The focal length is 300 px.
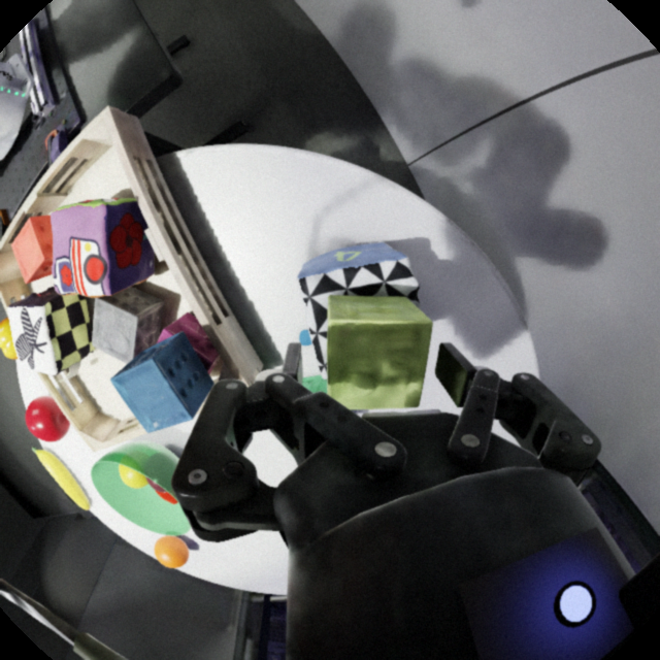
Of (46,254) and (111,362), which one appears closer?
(46,254)

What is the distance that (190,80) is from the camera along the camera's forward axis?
0.955 metres

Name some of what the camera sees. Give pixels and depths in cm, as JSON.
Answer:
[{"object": "patterned cube", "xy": [370, 268], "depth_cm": 18.9}, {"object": "light green block", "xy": [361, 340], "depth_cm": 15.0}, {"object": "blue block", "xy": [168, 371], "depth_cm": 19.2}, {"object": "orange sphere", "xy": [170, 554], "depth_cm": 38.4}]

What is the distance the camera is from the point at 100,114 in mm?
157

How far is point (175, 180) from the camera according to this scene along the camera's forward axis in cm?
23.3

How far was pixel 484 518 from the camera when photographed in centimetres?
3.3

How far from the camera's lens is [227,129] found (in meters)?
1.028

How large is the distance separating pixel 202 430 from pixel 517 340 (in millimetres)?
335

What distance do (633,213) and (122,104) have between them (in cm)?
76.6

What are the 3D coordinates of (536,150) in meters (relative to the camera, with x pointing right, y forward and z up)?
(0.411, 0.413, 0.358)

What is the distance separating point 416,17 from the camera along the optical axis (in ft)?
1.326

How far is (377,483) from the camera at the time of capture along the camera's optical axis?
71mm

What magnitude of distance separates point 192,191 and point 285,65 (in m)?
1.295

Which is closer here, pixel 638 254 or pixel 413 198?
pixel 413 198

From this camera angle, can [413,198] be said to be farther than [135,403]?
Yes

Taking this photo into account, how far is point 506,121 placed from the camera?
0.439 metres

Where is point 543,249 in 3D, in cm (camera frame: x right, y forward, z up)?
(52.2, 57.6, 19.8)

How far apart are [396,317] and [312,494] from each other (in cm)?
11.0
